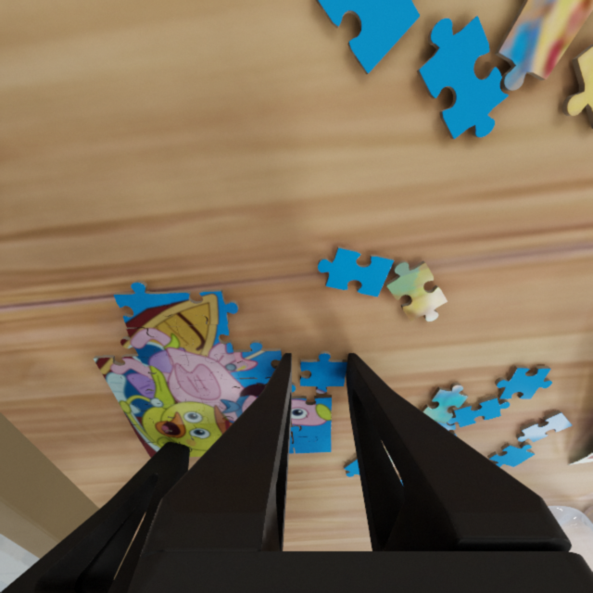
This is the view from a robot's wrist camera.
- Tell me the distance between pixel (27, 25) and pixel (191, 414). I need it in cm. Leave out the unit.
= 14.3
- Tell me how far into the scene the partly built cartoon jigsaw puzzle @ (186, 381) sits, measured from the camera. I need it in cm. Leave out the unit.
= 12.7
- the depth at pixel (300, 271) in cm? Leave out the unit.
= 10.1
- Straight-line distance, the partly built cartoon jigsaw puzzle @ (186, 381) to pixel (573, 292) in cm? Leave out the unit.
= 16.1
